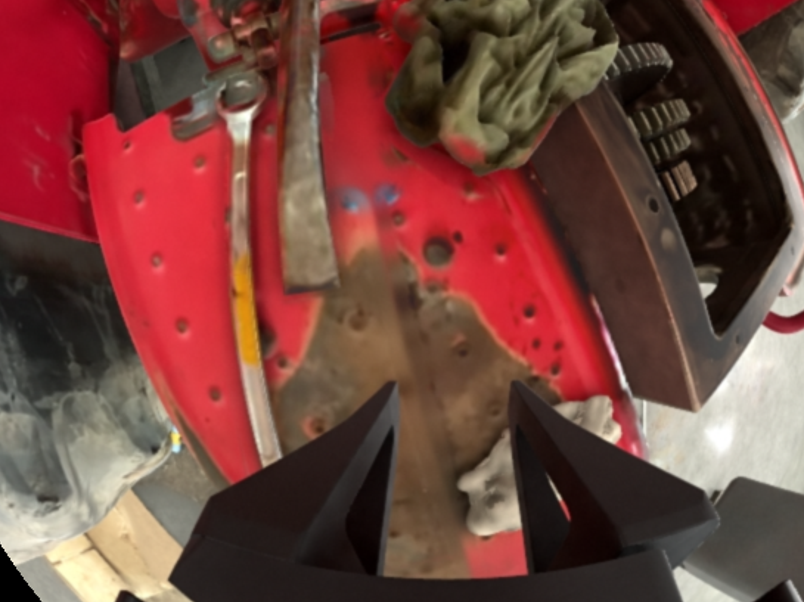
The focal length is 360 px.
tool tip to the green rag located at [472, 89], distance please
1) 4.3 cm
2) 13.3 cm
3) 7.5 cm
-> 2)
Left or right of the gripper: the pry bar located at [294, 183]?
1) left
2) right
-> 1)
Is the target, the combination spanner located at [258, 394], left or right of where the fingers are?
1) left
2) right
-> 1)
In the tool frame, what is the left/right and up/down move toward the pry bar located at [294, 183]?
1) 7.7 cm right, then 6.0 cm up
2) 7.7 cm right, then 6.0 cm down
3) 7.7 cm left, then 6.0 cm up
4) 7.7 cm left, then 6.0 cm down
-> 3)
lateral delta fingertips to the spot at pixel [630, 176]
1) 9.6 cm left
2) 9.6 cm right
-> 2)
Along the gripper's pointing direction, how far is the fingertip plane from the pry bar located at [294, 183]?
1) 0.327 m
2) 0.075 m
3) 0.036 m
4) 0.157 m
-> 2)
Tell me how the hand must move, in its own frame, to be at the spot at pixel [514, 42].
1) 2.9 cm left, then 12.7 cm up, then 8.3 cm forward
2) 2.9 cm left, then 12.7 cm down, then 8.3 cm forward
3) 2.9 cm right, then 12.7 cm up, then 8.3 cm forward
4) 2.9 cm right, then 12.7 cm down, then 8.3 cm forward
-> 3)
